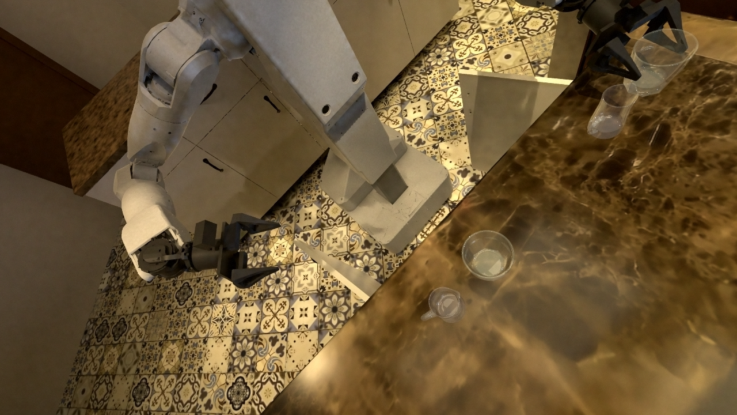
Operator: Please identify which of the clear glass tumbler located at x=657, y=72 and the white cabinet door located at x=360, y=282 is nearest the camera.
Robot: The clear glass tumbler.
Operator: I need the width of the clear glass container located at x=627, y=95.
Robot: 54 mm.
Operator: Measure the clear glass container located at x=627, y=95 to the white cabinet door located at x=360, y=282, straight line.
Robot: 830 mm.
